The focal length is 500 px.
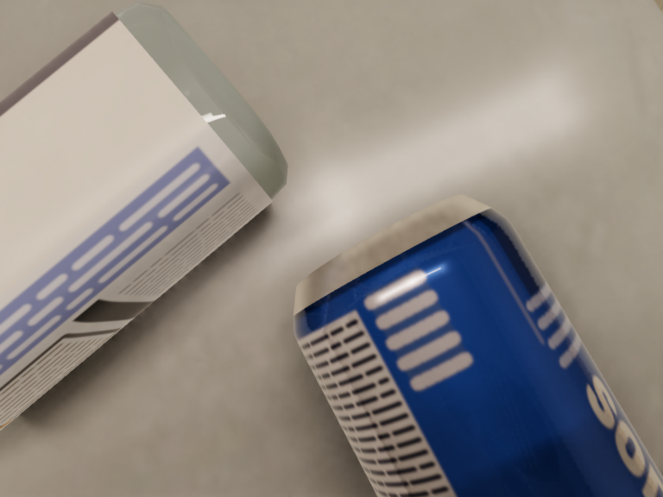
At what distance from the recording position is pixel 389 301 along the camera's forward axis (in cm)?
10.5

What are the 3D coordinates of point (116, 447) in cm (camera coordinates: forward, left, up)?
(16.9, 7.3, -6.8)

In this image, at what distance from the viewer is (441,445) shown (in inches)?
4.06

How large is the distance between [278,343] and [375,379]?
0.224 ft

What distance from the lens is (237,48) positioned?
0.183m

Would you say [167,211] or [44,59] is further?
[44,59]

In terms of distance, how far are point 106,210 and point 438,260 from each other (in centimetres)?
7.8

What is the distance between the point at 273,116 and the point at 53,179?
3.24 inches

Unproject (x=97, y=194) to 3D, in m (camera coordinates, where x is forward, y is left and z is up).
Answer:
(0.117, 0.055, 0.013)

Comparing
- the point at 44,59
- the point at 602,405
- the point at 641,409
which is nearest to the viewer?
the point at 602,405

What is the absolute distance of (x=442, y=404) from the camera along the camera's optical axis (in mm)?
103

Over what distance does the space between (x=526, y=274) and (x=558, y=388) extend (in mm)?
25

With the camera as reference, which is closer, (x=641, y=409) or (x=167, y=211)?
(x=167, y=211)

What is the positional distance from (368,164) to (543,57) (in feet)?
0.241

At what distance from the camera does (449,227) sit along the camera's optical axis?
0.363 feet

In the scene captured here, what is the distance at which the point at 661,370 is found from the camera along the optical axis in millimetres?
163

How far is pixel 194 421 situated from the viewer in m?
0.169

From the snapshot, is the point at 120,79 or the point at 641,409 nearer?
the point at 120,79

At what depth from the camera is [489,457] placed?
0.330 feet

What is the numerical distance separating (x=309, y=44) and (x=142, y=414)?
0.144 m

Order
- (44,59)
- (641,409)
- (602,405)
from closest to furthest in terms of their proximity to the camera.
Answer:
(602,405)
(641,409)
(44,59)

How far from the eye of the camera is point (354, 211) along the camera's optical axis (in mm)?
174

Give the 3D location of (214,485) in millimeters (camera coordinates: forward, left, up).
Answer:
(166, 39, -80)
